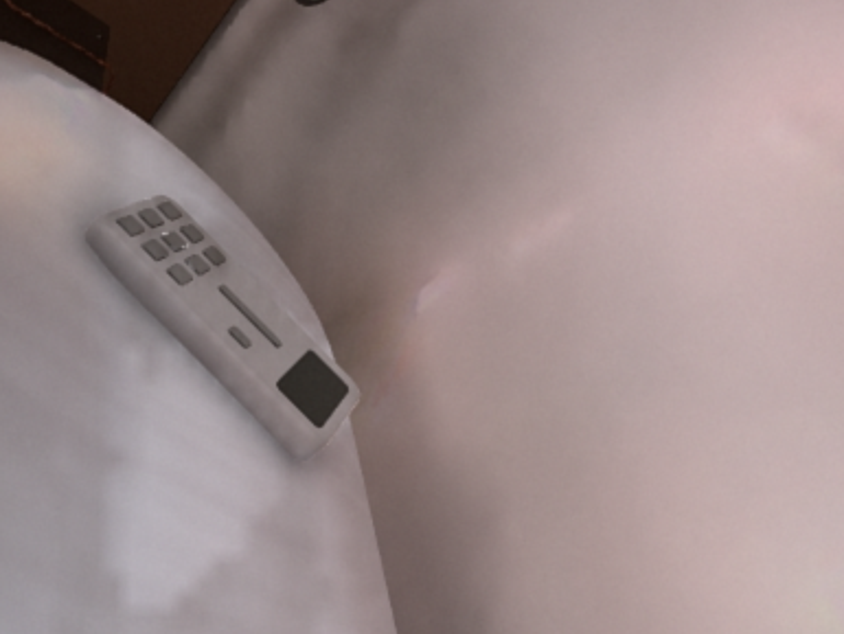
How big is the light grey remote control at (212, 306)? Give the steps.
True size ≈ 14.9 cm
Edge pixels: (115, 208), (335, 431)
Apparent size = √((335 - 115)² + (431 - 208)²) = 313 px
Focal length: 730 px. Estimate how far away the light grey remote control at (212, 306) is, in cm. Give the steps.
Depth = focal length · true size / apparent size = 730 · 14.9 / 313 = 34.8 cm
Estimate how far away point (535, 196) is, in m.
0.655
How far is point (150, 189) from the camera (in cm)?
40.6
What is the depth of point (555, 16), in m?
0.731
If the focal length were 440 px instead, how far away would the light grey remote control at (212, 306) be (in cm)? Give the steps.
Depth = focal length · true size / apparent size = 440 · 14.9 / 313 = 20.9 cm
